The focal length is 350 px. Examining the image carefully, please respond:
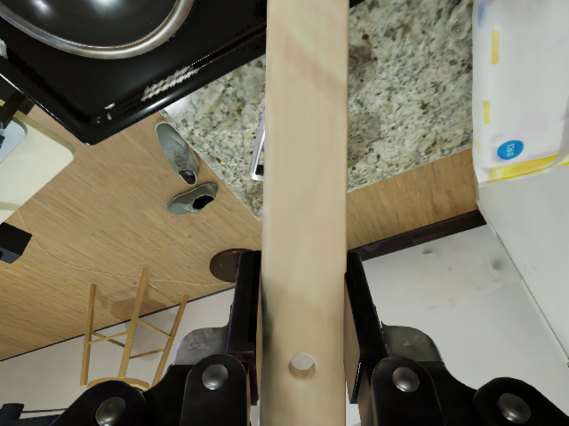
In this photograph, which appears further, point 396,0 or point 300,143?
point 396,0

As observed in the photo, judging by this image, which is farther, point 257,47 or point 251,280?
point 257,47

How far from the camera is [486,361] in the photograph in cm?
156.2

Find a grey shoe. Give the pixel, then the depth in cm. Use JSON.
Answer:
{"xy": [190, 196], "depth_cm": 167.1}

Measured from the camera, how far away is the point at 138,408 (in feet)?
0.209

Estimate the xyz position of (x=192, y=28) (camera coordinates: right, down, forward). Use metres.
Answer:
(-0.079, -0.159, 0.303)

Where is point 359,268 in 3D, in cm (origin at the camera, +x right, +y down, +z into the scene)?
(2.1, 1.6, 9.9)

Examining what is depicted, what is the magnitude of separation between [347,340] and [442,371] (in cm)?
2.4

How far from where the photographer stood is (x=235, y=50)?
1.025ft

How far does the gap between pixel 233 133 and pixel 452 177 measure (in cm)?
160.9

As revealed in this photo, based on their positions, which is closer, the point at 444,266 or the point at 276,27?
the point at 276,27

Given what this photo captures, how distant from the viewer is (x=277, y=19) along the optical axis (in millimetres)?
92

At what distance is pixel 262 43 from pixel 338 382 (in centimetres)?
29.0

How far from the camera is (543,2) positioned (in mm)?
300

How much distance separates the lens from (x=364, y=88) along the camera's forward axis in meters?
0.416

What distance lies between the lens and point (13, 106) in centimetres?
53.6

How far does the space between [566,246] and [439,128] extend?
0.813 m

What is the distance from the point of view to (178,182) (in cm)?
167.2
